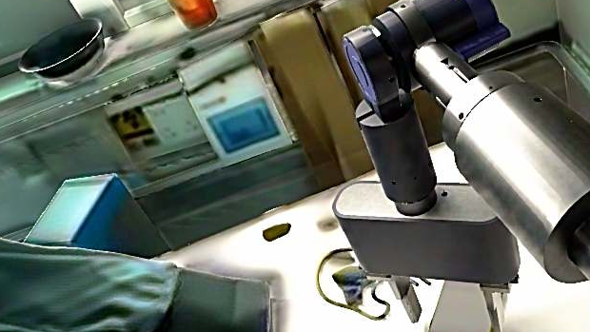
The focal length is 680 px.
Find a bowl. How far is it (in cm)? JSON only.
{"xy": [73, 60], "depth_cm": 102.7}
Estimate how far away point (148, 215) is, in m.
1.287
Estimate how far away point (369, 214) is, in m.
0.598
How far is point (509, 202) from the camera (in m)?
0.354
